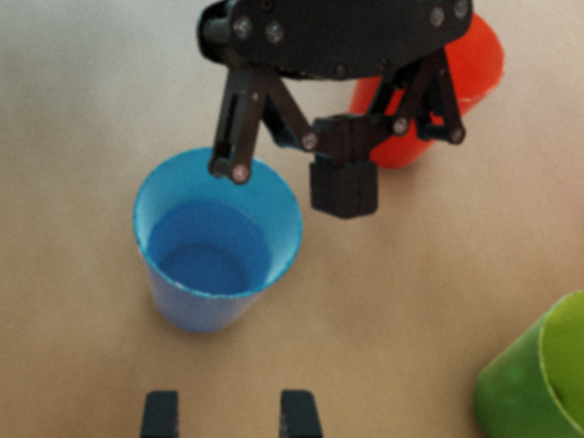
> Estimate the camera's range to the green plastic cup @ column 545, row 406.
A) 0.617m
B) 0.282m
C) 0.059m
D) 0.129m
B) 0.282m
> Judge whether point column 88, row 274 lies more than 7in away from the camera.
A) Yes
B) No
A) Yes
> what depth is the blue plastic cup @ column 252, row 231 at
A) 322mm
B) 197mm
A) 322mm
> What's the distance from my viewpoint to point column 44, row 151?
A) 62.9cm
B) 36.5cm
B) 36.5cm
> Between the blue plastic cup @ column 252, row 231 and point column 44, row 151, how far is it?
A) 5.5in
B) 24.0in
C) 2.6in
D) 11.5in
A) 5.5in
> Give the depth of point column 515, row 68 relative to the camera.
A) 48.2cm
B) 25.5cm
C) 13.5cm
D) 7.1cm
A) 48.2cm
